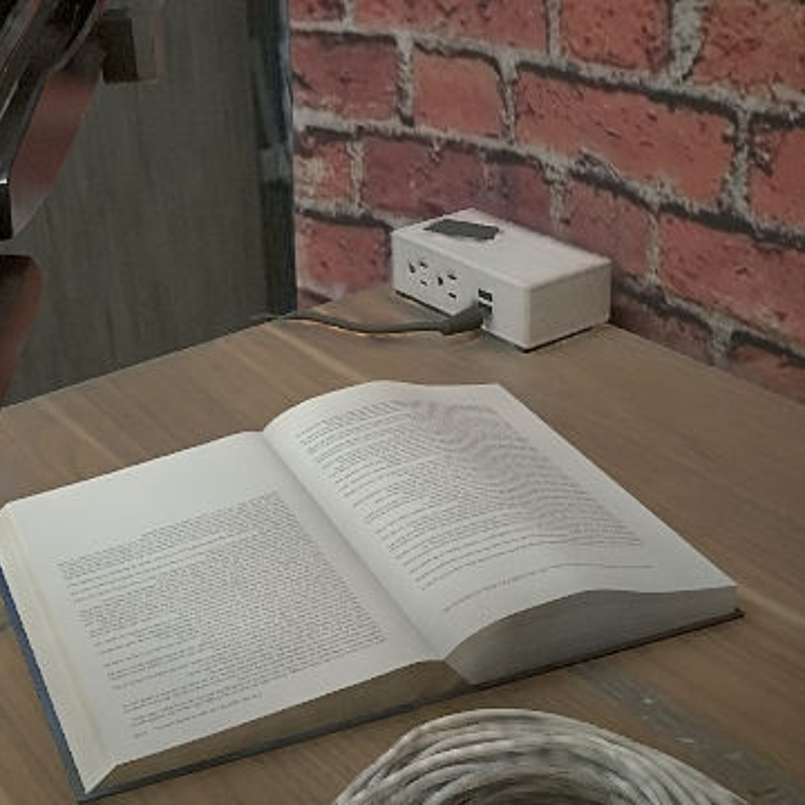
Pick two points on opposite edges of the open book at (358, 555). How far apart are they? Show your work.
Actual size: about 30.7 cm
Edges: (22, 650), (615, 483)
Size in pixels = sqrt((615 - 22)^2 + (650 - 483)^2) = 616 px
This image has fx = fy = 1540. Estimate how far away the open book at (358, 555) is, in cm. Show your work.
Depth = focal length * actual size / size in pixels = 1540 * 30.7 / 616 = 76.8 cm
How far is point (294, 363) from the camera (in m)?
0.984
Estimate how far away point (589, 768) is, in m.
0.573
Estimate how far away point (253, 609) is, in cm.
70.6
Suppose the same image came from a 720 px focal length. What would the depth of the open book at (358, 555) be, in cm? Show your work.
Depth = focal length * actual size / size in pixels = 720 * 30.7 / 616 = 35.9 cm
